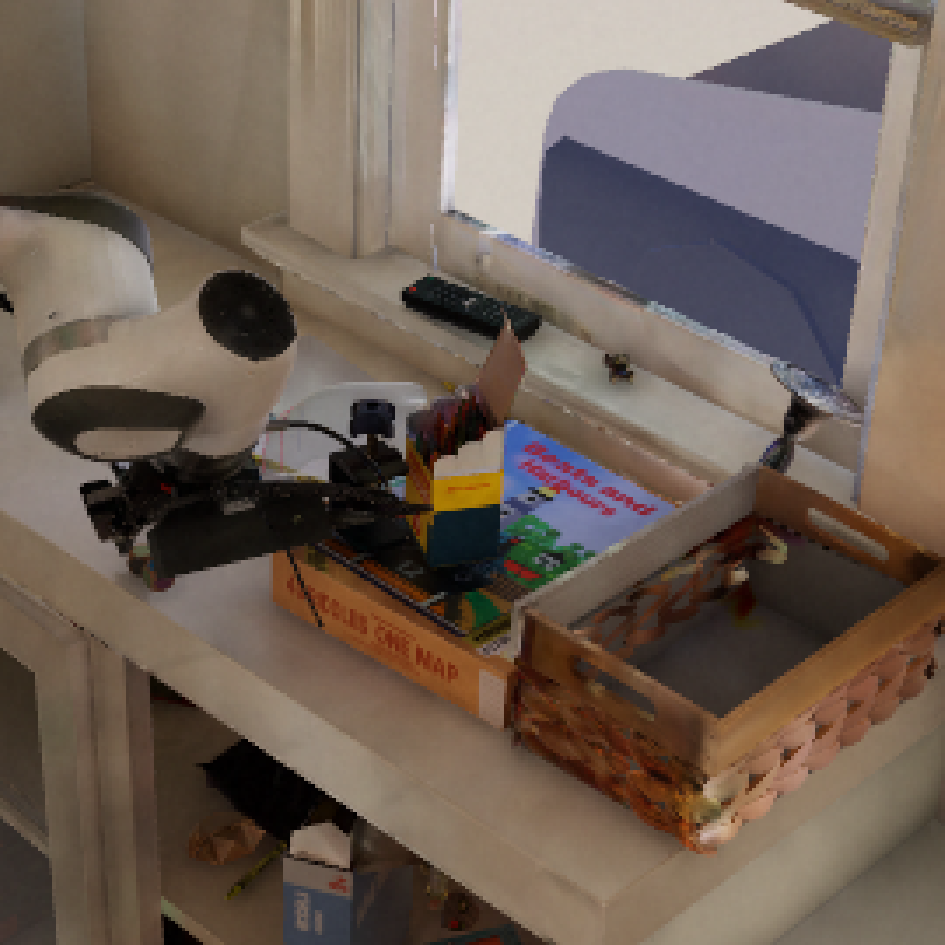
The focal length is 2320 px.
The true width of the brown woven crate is 0.2 meters.
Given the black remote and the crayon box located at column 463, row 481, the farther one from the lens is the black remote.
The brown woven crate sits 1.9 meters from the camera.
